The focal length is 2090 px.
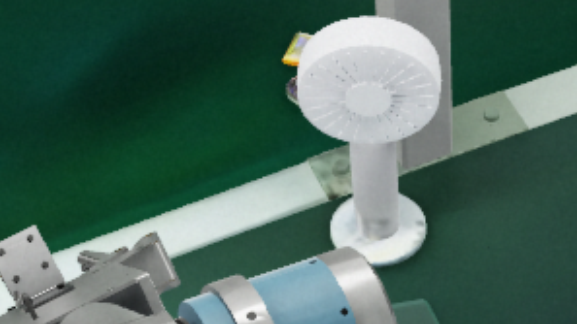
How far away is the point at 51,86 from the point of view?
1.619 meters

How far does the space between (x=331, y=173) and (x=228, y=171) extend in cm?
8.5

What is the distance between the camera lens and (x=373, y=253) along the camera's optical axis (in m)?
1.448

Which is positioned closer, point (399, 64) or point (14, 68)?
point (399, 64)

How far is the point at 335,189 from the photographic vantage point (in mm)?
1496

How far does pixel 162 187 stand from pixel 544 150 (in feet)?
0.923

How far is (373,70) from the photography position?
133.3 cm

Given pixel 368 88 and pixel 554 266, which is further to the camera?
pixel 554 266

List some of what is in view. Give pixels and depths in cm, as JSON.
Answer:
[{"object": "small white desk fan", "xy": [368, 103], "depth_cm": 135.1}, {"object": "white rail", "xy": [554, 96], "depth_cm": 154.6}]

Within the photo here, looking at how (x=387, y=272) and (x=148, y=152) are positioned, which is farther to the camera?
(x=148, y=152)

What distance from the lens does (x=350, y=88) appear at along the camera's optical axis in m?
1.343

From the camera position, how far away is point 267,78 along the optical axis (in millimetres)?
1608

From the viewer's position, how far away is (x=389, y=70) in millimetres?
1330

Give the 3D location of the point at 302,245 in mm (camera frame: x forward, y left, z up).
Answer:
(1467, -10, -59)

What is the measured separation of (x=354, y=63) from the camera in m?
1.328

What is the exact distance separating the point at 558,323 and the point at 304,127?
0.273 m

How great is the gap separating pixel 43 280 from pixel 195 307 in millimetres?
221

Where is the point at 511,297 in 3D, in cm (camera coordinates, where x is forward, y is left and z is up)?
(142.2, -15.2, -9.3)
